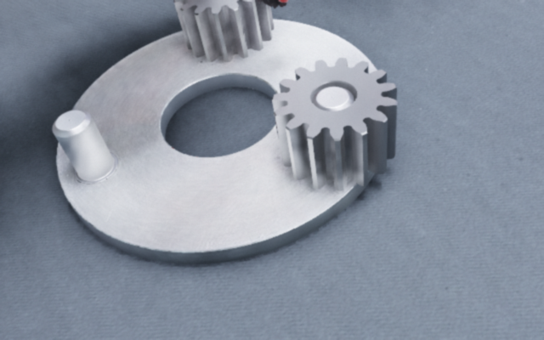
### please estimate depth for the surface at x=229, y=19
Answer in cm. A rough figure will do. Say it as you would aloud.
Twenty-four centimetres

### please estimate depth for the silver carrier plate @ x=121, y=185
Answer in cm. A rough figure will do. Say it as you would aloud.
Twenty-one centimetres

### please estimate depth for the surface at x=131, y=150
Answer in cm. A rough figure will do. Say it as you would aloud.
Twenty-two centimetres

### please estimate depth for the surface at x=536, y=198
Answer in cm. A rough figure will do. Say it as you would aloud.
Nineteen centimetres

### please estimate depth for the surface at x=415, y=34
Answer in cm. A rough figure will do. Say it as you would aloud.
Twenty-six centimetres

